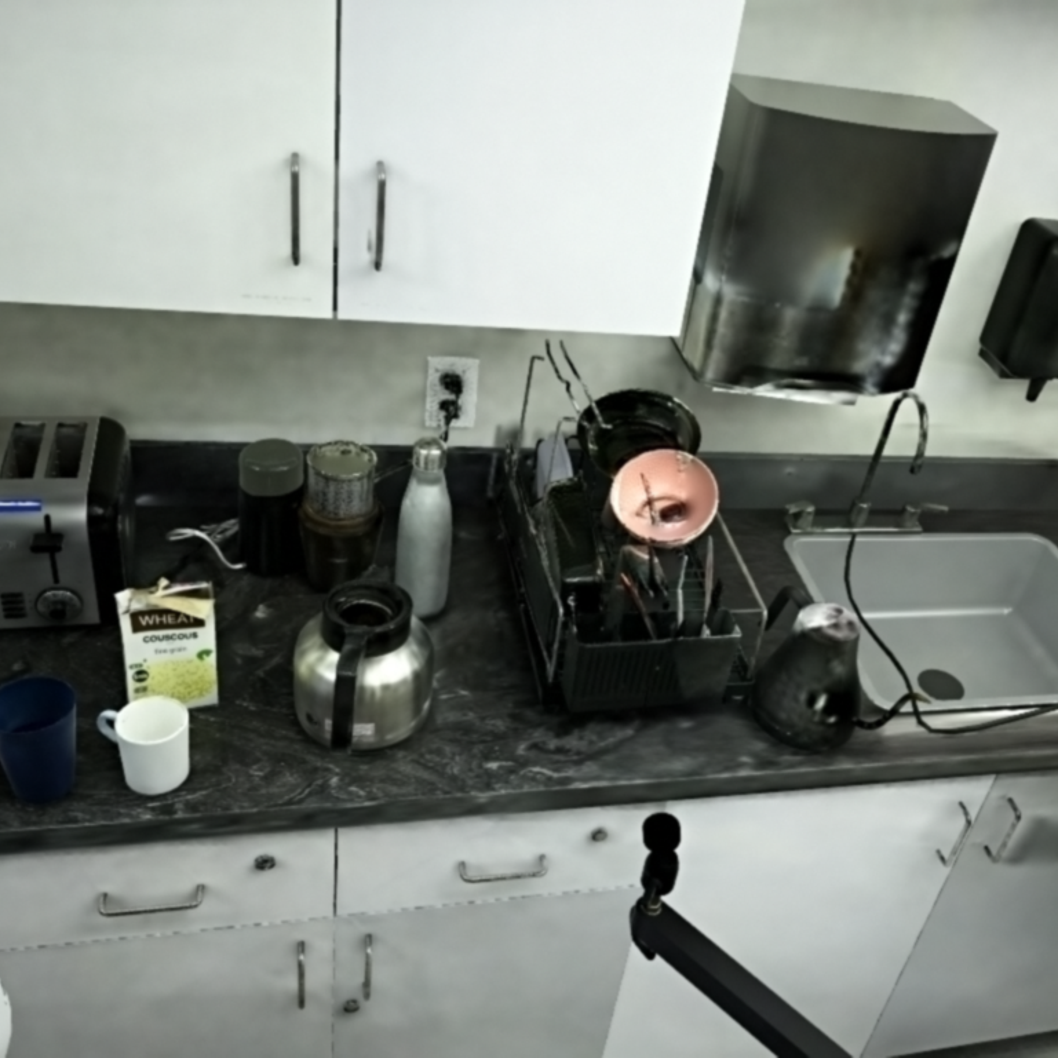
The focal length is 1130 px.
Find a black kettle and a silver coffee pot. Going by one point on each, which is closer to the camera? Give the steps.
Black kettle: at (799, 699), depth ≈ 143.1 cm
Silver coffee pot: at (380, 666), depth ≈ 128.2 cm
Comparison: 128.2 < 143.1
Closer: silver coffee pot
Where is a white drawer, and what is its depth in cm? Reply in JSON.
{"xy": [582, 836], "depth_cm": 141.0}
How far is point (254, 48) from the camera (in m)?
1.058
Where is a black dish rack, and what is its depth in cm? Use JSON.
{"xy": [536, 584], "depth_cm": 146.5}
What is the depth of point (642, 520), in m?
1.607
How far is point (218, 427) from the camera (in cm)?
161.6
